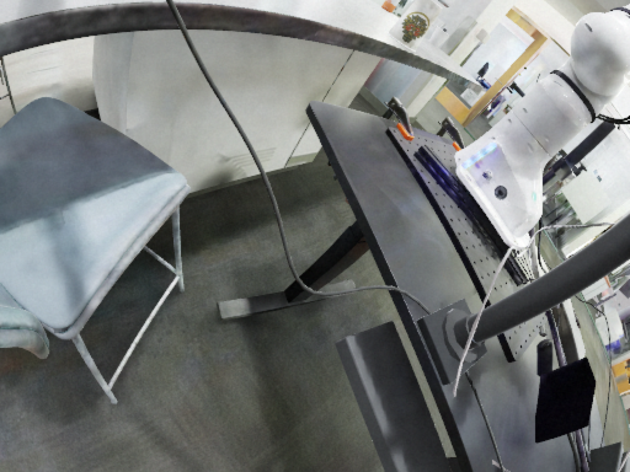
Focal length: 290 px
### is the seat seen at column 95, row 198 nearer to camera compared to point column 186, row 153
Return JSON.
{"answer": true}

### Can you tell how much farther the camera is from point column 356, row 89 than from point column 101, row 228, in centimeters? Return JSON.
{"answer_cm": 79.1}

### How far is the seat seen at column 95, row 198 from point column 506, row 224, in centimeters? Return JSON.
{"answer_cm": 73.3}

